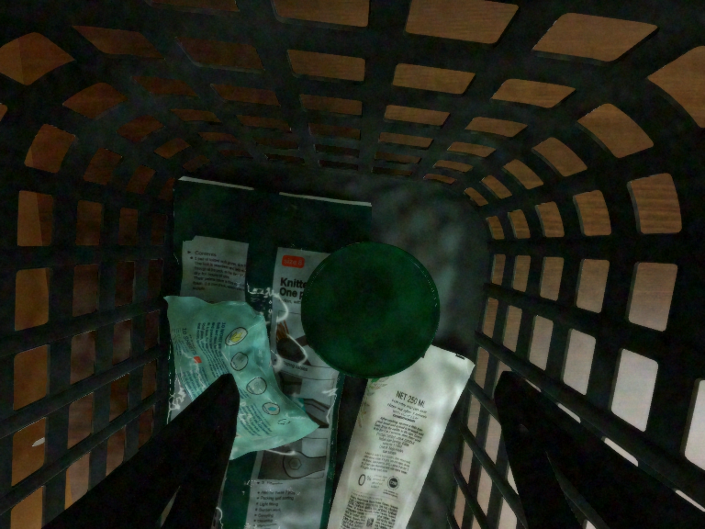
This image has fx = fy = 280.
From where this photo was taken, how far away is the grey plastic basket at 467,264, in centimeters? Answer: 21.5 centimeters.
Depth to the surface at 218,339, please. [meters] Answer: 0.166 meters.
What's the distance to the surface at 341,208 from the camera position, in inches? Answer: 7.8 inches.
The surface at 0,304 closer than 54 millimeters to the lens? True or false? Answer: False.
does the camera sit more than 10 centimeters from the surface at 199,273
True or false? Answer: True.
